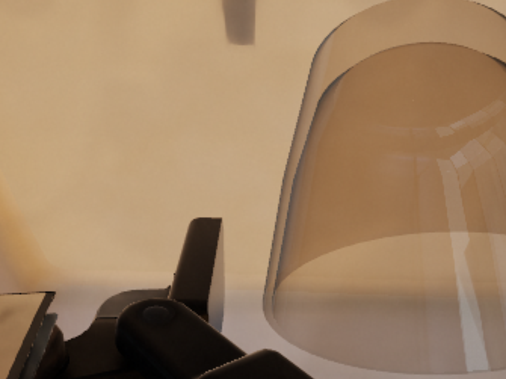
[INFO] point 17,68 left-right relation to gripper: Left.
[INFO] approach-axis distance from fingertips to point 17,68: 53 mm.
